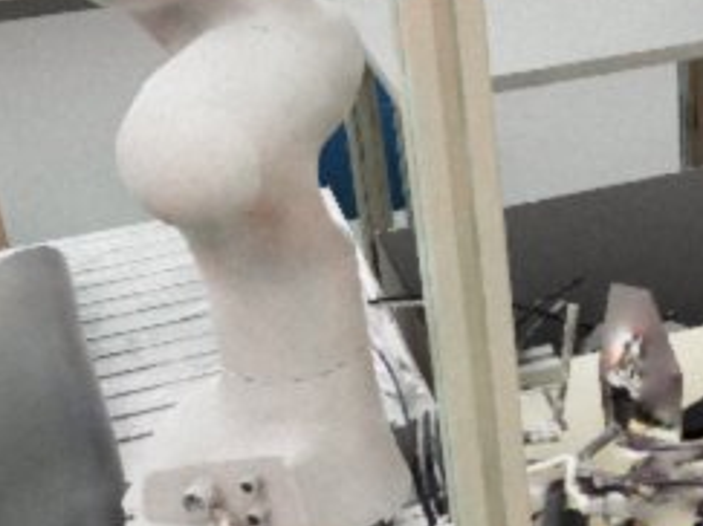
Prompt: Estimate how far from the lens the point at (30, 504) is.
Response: 1.16 m.

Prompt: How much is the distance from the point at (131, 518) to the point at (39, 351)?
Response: 0.29 m.

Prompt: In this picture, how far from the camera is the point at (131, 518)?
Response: 1.12 m.

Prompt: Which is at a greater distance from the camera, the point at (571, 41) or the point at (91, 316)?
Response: The point at (571, 41).

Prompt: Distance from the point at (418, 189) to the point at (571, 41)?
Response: 1.70 m.

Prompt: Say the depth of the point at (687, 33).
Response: 2.15 m.

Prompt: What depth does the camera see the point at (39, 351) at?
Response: 1.36 m.

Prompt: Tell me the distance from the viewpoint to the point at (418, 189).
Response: 0.54 m.

